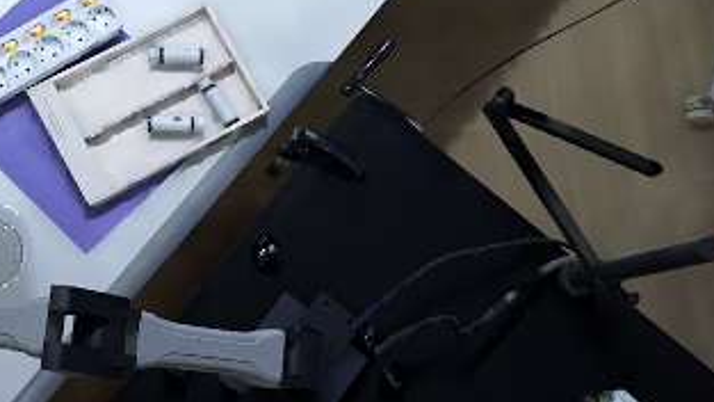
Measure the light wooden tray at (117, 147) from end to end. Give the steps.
Physical size ≈ 28.2 cm
Edges: (59, 149), (236, 54)
Size in pixels = √((236 − 59)² + (149 − 54)²) = 201 px
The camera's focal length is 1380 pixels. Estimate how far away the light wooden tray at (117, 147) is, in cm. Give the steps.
Distance = focal length × physical size ÷ size in pixels = 1380 × 28.2 ÷ 201 = 193.6 cm
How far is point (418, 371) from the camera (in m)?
1.870
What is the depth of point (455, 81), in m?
2.829
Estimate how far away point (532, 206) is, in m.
2.783
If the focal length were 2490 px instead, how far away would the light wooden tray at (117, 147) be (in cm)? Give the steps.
Distance = focal length × physical size ÷ size in pixels = 2490 × 28.2 ÷ 201 = 349.3 cm
